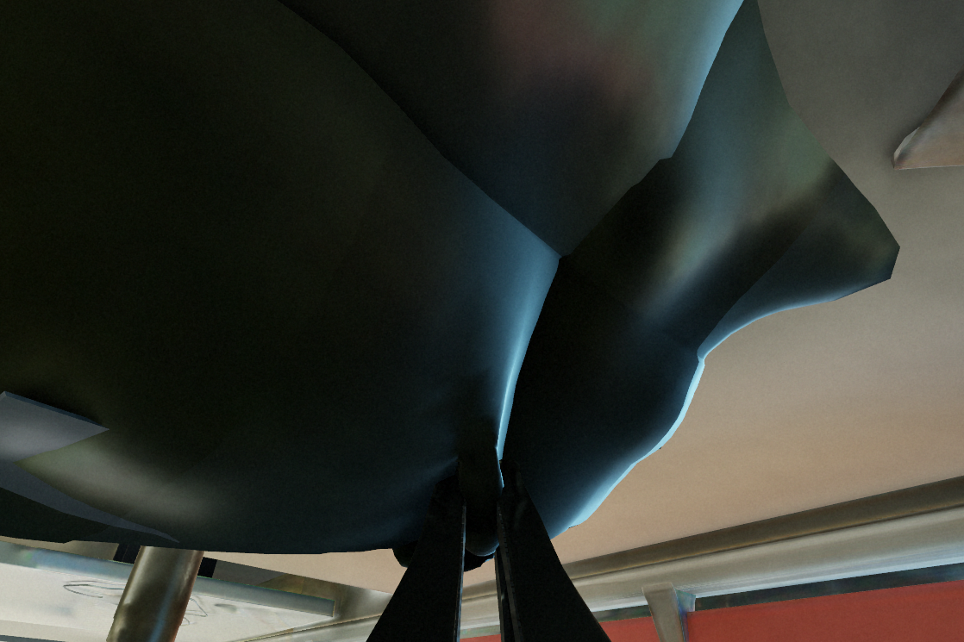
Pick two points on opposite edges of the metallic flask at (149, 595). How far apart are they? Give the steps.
True span ~ 7.3 cm
Opposite edges: (125, 587), (186, 607)
Span in pixels = sqrt((186 - 125)**2 + (607 - 587)**2) = 64 px
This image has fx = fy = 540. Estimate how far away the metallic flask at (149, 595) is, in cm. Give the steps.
Depth = focal length * true span / span in pixels = 540 * 7.3 / 64 = 61.6 cm
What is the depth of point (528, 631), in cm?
7.9
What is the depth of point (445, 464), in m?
0.108
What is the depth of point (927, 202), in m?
0.267
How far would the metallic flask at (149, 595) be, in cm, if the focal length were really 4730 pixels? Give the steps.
Depth = focal length * true span / span in pixels = 4730 * 7.3 / 64 = 539.5 cm
